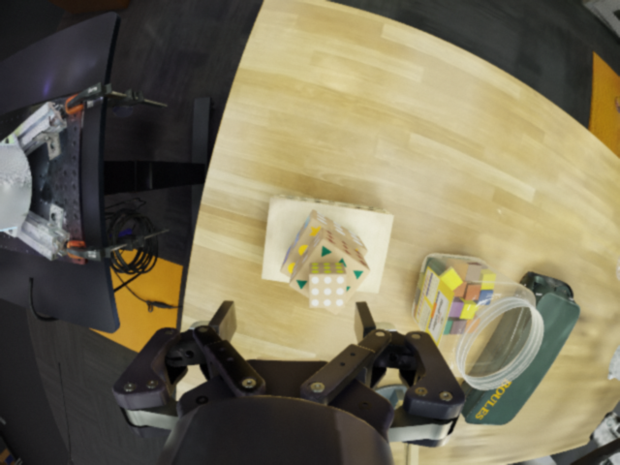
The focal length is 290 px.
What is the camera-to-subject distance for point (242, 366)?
0.109 m

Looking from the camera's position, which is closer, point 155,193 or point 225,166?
point 225,166

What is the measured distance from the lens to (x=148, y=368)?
0.106 metres

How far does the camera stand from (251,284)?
1.492 ft

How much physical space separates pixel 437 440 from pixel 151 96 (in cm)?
139.7

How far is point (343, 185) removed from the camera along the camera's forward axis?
42.1 centimetres

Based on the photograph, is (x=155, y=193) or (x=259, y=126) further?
(x=155, y=193)

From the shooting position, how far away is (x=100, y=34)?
1.120ft

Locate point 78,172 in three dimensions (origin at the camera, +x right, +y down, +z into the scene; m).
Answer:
(-0.391, -0.101, 0.385)

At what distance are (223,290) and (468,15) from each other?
1.475 meters

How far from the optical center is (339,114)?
40.0cm

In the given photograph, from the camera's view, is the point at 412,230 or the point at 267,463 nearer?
the point at 267,463

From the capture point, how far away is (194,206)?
110.3 cm

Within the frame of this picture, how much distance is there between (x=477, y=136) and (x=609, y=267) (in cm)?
51.2

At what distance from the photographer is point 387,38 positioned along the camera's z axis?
373 mm

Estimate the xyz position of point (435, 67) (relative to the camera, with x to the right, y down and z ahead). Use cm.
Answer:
(19.5, -25.6, 37.9)

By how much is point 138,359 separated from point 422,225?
413 mm
